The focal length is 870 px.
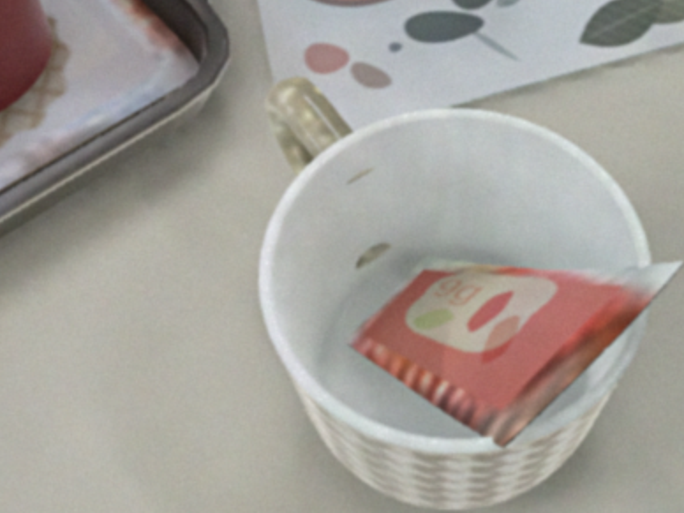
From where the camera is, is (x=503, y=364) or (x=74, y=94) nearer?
(x=503, y=364)

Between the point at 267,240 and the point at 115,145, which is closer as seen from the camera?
the point at 267,240

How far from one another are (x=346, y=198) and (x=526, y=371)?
0.06m

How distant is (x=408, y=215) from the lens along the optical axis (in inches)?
8.84

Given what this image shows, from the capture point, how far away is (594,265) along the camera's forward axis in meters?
0.20

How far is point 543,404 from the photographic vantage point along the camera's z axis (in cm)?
15.4

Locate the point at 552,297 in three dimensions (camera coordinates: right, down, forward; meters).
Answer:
(0.044, 0.009, 0.180)

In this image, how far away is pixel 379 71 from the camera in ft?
0.92

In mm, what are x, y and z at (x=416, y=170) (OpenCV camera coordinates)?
(18, -21, 210)

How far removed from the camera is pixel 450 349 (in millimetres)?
190

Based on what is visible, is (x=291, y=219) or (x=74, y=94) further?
(x=74, y=94)

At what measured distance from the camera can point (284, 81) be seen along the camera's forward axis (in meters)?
0.21

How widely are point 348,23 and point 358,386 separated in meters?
0.13

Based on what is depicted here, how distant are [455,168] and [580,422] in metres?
0.07

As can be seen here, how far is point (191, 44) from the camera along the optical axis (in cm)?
28.6

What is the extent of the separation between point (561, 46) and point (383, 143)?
11.2 cm

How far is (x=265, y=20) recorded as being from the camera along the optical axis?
0.972 ft
